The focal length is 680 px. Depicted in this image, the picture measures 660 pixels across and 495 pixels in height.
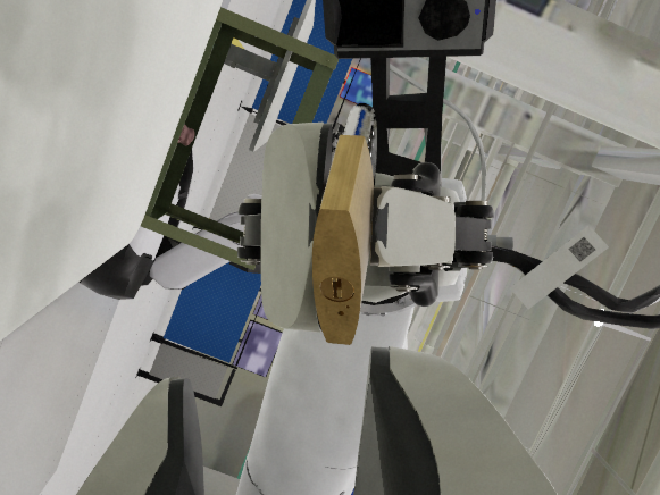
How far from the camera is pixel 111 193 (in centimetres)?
56.0

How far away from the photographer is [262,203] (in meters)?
0.220

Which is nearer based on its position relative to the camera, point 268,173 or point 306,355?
point 268,173

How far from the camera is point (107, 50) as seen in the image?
40.6cm

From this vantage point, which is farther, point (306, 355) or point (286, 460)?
point (286, 460)

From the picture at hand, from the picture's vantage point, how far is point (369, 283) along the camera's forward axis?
253 millimetres

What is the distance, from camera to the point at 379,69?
0.300 m

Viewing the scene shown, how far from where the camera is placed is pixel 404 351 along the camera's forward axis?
84 mm

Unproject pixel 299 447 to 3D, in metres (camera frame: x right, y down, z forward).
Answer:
(-0.020, 0.129, 0.436)

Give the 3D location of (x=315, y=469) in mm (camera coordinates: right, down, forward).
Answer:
(-10, 145, 444)

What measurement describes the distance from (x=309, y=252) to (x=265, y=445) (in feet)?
1.009

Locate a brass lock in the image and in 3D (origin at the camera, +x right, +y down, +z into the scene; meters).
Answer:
(344, 226), at (0.003, -0.005, 0.153)

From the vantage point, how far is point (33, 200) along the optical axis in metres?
0.381

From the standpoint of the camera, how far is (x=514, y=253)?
0.298 meters

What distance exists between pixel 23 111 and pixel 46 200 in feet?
0.306

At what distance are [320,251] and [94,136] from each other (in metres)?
0.338

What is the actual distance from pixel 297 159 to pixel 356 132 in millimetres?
19

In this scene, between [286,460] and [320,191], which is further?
[286,460]
